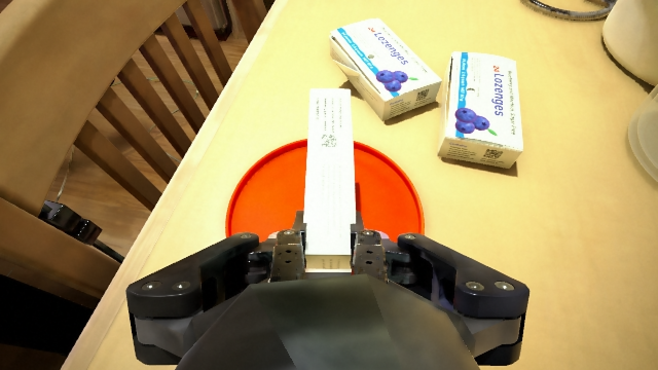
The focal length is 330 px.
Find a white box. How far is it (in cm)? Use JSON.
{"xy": [338, 190], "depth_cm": 19.0}
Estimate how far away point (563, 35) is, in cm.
41.3
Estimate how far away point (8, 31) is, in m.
0.243
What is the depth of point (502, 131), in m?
0.289
